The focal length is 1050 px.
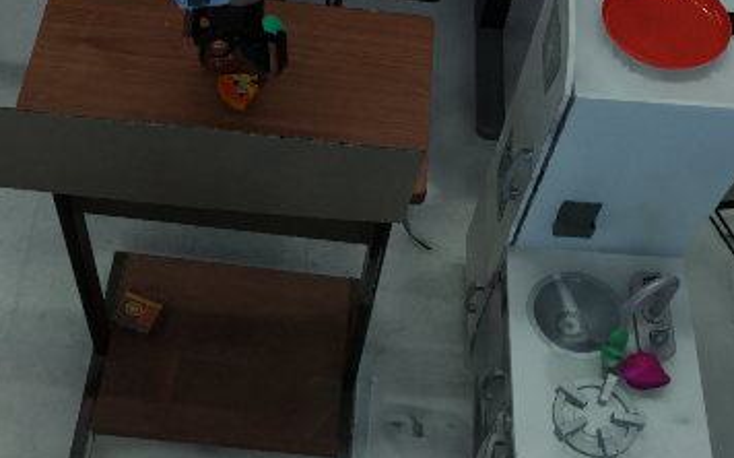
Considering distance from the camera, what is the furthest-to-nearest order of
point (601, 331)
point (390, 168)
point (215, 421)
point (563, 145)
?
1. point (215, 421)
2. point (601, 331)
3. point (563, 145)
4. point (390, 168)

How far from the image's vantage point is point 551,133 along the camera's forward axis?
156.5cm

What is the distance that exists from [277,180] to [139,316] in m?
0.774

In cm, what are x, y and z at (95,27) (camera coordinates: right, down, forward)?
(-41.1, -30.4, 159.2)

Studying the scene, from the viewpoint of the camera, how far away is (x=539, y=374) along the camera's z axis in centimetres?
167.7

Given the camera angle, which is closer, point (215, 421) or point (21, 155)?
point (21, 155)

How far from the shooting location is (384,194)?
1.441 meters

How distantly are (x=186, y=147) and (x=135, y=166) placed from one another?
0.101m

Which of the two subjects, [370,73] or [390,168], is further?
[370,73]

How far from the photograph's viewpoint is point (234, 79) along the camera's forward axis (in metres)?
1.541

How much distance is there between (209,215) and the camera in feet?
5.445

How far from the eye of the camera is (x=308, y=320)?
2.136 meters

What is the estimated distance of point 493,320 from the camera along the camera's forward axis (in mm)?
1900

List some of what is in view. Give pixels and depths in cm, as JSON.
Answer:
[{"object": "pink beet", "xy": [640, 370], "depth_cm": 165.6}, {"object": "toy fridge", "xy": [535, 124], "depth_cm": 166.5}, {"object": "red plate", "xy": [642, 3], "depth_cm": 161.4}, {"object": "grey-brown panel", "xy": [209, 174], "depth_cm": 141.0}]

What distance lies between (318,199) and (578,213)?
47.9 cm

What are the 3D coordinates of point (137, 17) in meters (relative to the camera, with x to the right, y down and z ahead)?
(-0.352, -0.322, 1.612)

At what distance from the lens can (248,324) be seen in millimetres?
2116

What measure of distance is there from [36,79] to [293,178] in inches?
16.96
